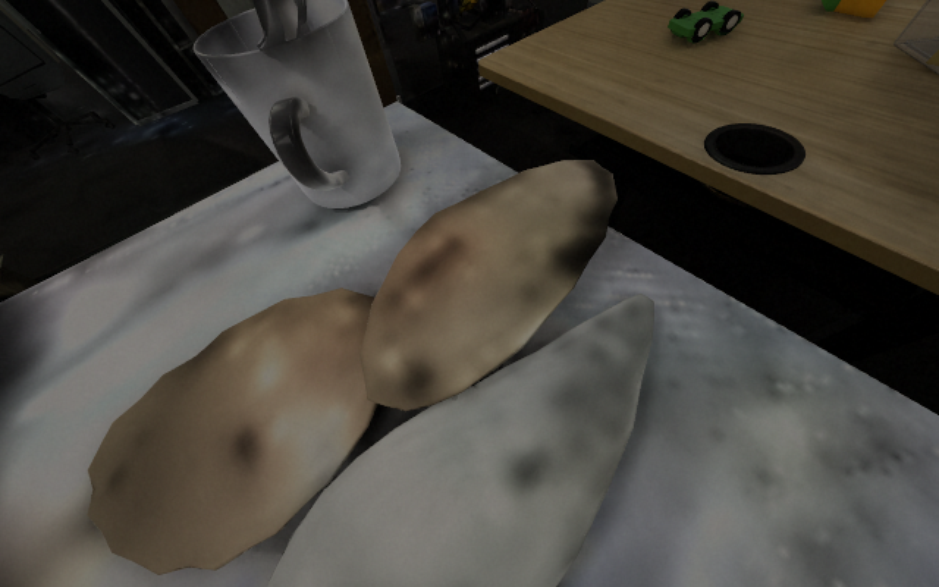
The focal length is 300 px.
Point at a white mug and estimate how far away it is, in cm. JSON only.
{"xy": [310, 79], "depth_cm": 12.9}
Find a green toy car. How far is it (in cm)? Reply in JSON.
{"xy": [706, 19], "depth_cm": 45.3}
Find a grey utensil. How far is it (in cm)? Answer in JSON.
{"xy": [272, 35], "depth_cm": 11.4}
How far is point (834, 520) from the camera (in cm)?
8.9
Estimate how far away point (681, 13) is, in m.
0.48
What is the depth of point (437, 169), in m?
0.20
